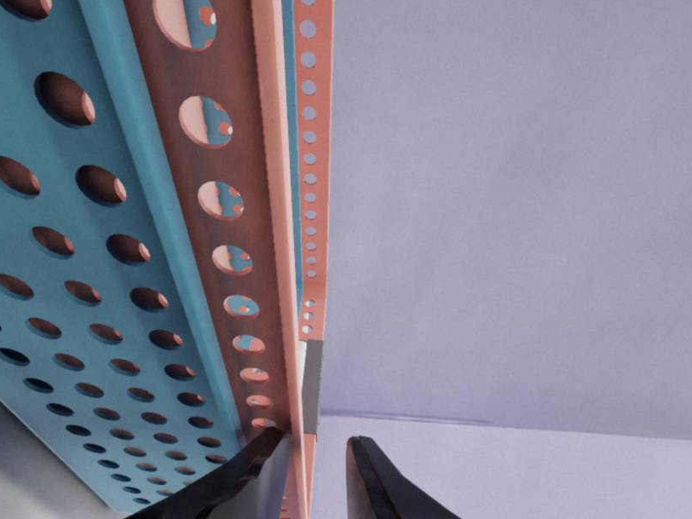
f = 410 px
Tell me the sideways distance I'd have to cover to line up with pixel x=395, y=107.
right: 6 centimetres
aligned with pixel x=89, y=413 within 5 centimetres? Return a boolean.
false
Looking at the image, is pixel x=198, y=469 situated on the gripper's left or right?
left
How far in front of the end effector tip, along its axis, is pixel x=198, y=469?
1 centimetre
